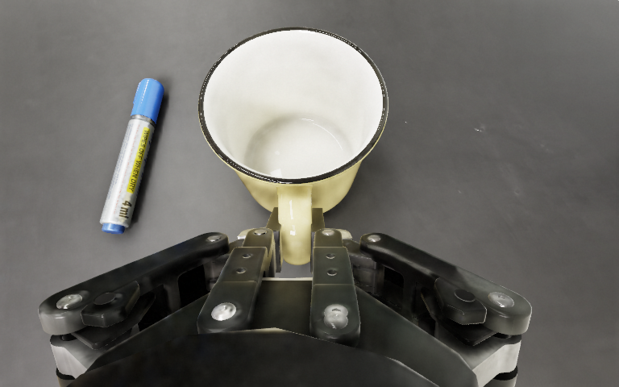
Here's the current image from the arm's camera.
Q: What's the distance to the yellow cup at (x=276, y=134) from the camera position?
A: 22.8 centimetres.
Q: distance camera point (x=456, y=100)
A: 25.1 centimetres.
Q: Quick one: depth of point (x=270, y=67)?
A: 17.9 centimetres.
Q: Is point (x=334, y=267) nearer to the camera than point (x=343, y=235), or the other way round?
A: Point (x=334, y=267).
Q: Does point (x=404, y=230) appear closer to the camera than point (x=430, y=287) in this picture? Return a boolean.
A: False
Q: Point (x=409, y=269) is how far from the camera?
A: 9.7 centimetres.
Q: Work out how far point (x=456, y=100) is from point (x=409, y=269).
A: 20.9 centimetres.
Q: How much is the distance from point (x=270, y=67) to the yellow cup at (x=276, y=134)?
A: 5.8 centimetres.
